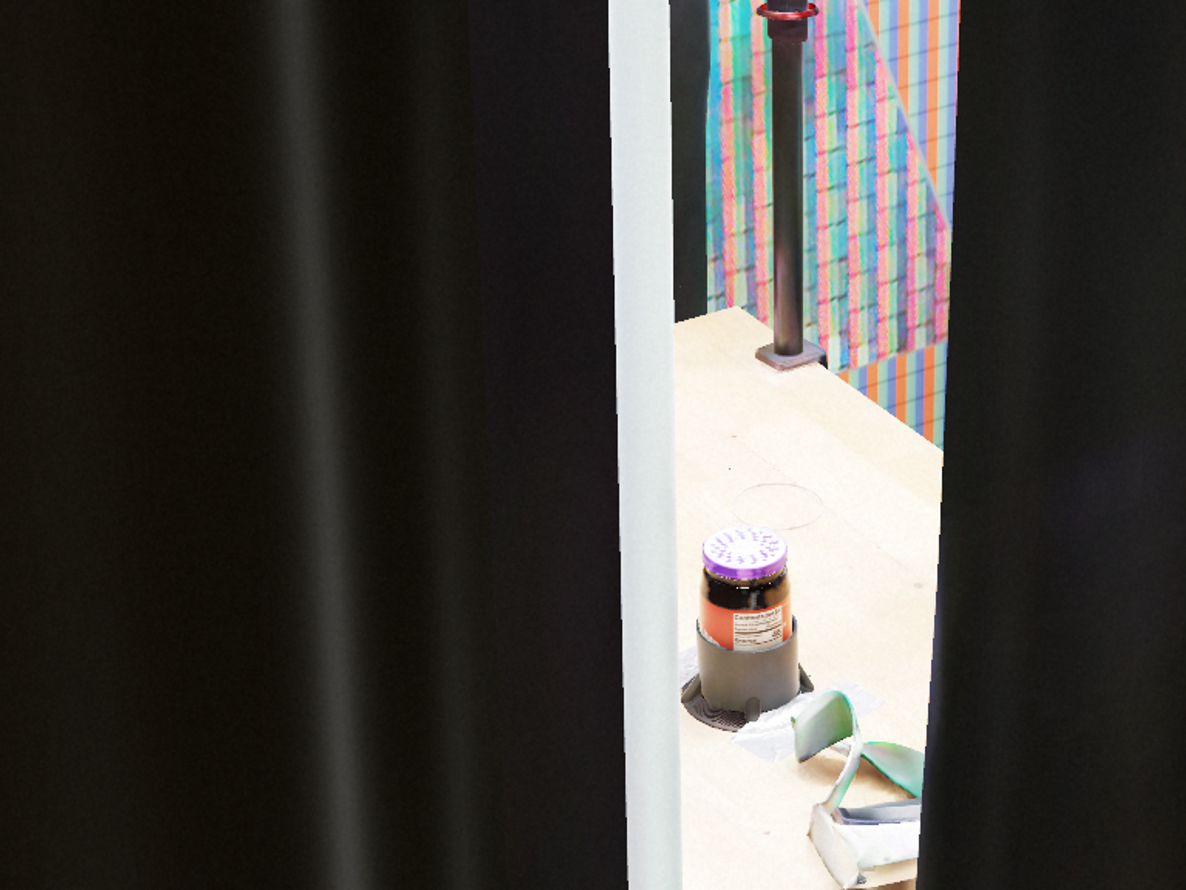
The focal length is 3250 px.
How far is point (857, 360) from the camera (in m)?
3.600
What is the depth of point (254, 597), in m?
1.408
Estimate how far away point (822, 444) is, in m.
2.913
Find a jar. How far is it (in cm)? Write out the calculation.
Location: (769, 612)
Opposite edges: (699, 607), (791, 607)
Span in pixels = 791 - 699 = 92 px
Actual span ~ 7.1 cm
Depth = focal length * actual span / span in pixels = 3250 * 7.1 / 92 = 250.8 cm
